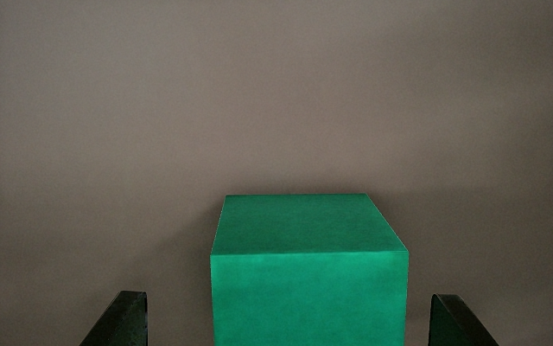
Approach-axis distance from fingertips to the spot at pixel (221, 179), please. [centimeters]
Around 2.3 cm to go.
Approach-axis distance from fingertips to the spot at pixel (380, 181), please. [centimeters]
Around 2.4 cm to go.
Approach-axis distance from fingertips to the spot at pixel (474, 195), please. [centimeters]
Around 2.5 cm to go.
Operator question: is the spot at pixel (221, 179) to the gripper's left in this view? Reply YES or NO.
YES
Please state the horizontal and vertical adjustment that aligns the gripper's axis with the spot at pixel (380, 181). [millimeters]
Move 31 mm to the right and 35 mm up.
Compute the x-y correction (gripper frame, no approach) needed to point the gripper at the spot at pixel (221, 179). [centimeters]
In the tool frame, pointing the fingers straight at the spot at pixel (221, 179) calls for a shift of 2.3 cm to the left and 3.6 cm up.
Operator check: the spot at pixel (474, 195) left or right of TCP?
Right, that's it.
